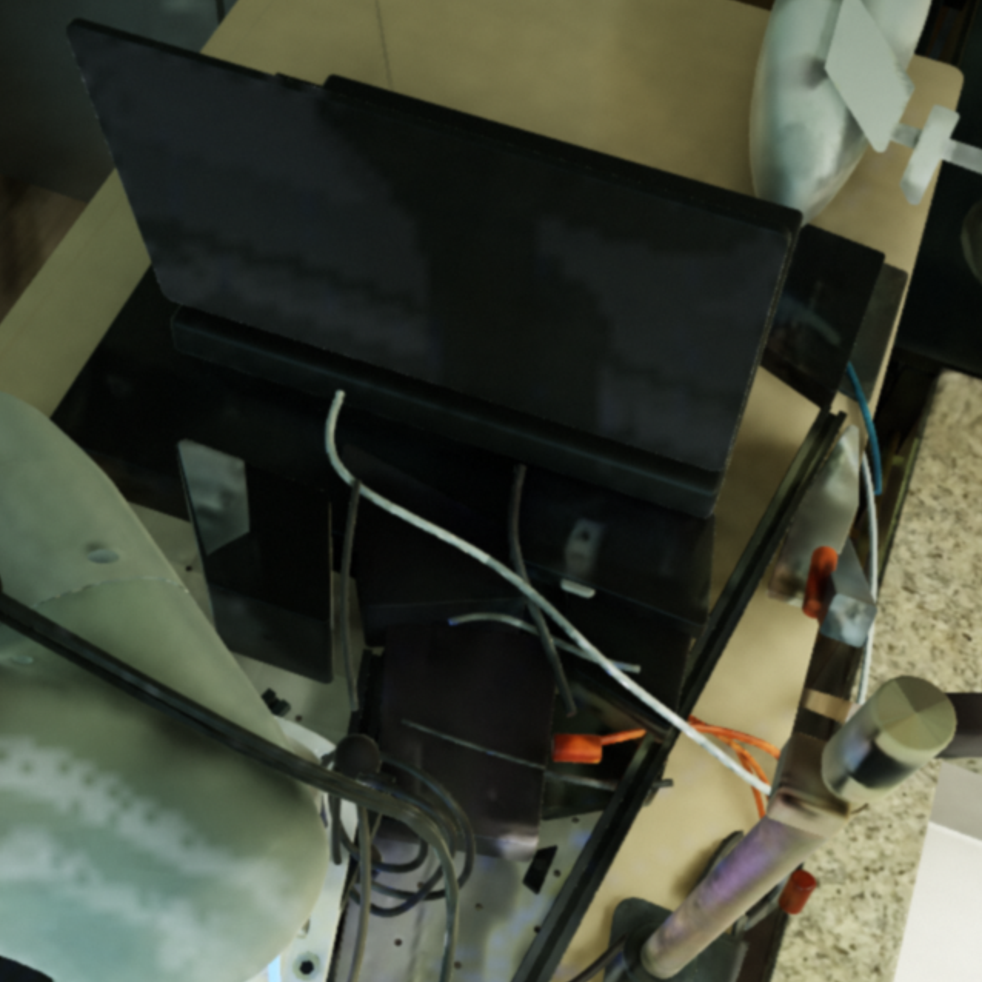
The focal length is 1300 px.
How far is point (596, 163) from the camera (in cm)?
101.3
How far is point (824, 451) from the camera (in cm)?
98.1
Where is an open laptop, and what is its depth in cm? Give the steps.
Position in the image: (539, 364)
Edges: (118, 172), (758, 366)
Size in the image = √((758 - 118)² + (366 - 172)²) = 669 px
Actual size ≈ 39.9 cm
Depth = focal length · actual size / size in the image = 1300 · 39.9 / 669 = 77.5 cm
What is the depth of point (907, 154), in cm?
122.5
